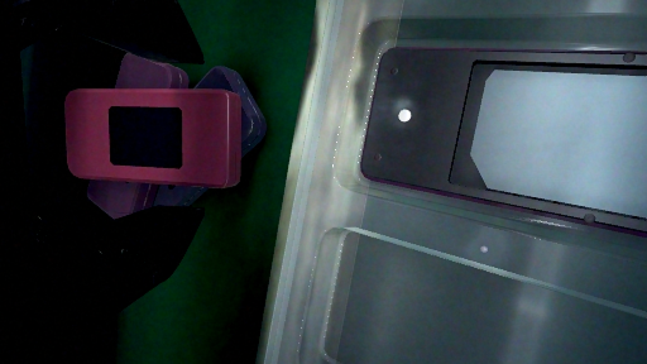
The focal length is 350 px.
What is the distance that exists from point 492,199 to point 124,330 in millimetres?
293

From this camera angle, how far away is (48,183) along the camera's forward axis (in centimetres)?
34.0

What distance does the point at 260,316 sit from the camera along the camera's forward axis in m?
0.218

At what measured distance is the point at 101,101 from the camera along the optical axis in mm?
205

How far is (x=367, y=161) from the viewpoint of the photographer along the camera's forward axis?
0.468 ft

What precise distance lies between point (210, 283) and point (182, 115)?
114mm

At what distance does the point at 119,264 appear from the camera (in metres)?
0.122

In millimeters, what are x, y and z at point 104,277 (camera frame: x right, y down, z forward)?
(-72, 31, 115)

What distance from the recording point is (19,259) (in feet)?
0.234

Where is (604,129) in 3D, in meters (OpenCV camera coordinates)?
(0.087, -0.016, 0.109)

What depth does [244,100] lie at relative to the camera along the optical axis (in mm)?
206

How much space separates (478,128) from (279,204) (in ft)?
0.405

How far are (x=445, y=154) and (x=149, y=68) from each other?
18.8cm

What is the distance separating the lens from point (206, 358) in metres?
0.240

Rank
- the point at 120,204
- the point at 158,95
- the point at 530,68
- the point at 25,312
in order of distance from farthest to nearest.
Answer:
1. the point at 120,204
2. the point at 158,95
3. the point at 530,68
4. the point at 25,312

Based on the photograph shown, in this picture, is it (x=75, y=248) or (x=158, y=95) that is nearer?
(x=75, y=248)

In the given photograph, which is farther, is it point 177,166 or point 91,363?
point 91,363
